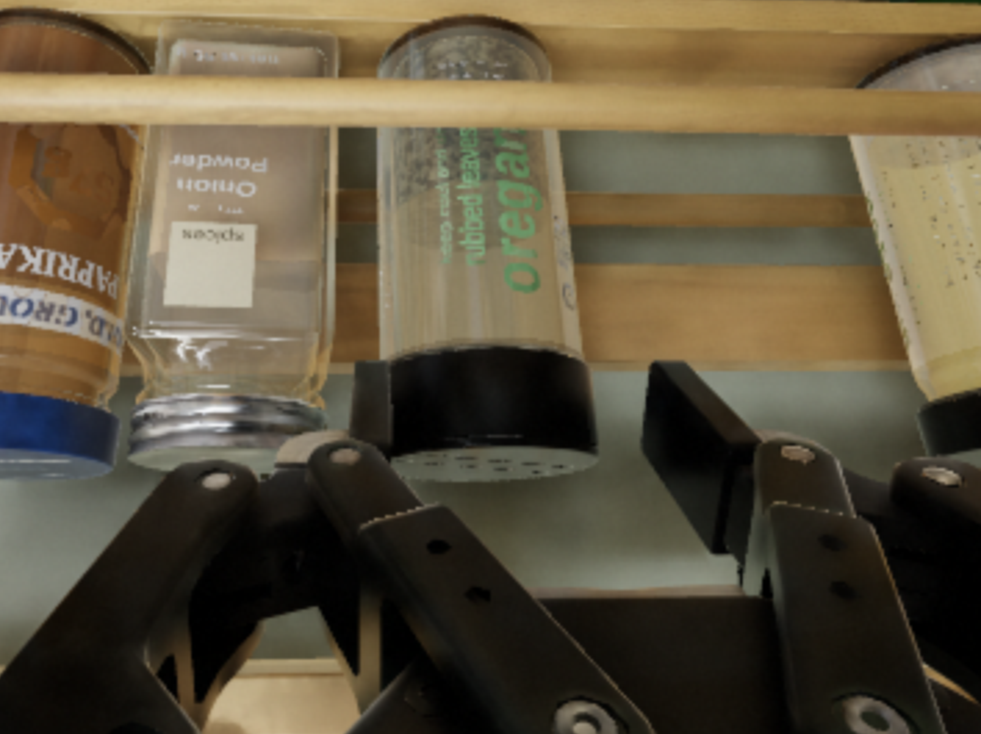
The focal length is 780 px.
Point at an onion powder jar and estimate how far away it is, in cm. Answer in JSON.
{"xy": [270, 322], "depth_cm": 16.6}
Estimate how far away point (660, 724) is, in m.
0.074
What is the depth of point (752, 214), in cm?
23.3
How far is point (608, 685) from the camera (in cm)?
7.0
